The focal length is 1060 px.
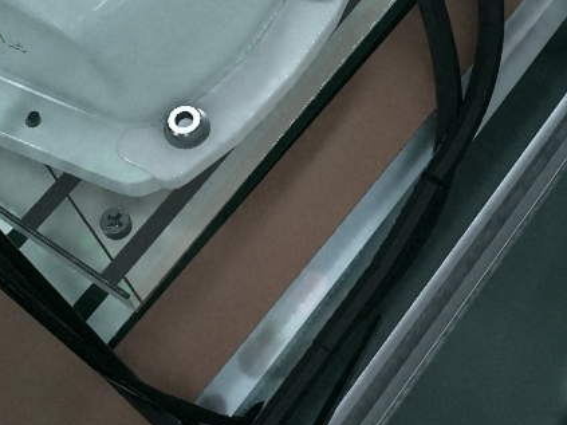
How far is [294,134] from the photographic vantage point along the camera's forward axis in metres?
0.411

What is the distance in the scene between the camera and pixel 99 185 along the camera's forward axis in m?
0.381

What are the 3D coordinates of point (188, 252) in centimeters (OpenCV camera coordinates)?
(-3.5, 1.5, 39.2)

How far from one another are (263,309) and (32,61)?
11.8cm

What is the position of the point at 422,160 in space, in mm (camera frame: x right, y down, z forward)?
(53, -20, 406)

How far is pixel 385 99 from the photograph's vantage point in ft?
1.343

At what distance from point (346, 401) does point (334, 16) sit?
0.594 m

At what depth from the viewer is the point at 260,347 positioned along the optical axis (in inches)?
14.88

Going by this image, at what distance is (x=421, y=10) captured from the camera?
0.407 meters

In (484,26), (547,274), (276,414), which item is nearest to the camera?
(276,414)

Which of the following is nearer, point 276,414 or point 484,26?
point 276,414

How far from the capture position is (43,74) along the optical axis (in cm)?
37.8

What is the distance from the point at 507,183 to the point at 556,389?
0.794 ft

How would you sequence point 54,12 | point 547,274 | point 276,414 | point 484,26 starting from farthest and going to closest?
point 547,274 → point 484,26 → point 276,414 → point 54,12

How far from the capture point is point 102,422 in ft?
1.185

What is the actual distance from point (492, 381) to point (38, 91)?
0.822 metres

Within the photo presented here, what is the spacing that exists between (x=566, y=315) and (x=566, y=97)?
0.243 metres

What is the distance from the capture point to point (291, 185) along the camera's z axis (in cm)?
39.6

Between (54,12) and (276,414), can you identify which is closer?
(54,12)

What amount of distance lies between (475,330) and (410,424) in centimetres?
12.6

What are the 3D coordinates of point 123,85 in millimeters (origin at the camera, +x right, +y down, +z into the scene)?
(-54, -43, 359)

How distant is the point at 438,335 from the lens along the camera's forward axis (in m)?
0.957

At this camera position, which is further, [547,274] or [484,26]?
[547,274]
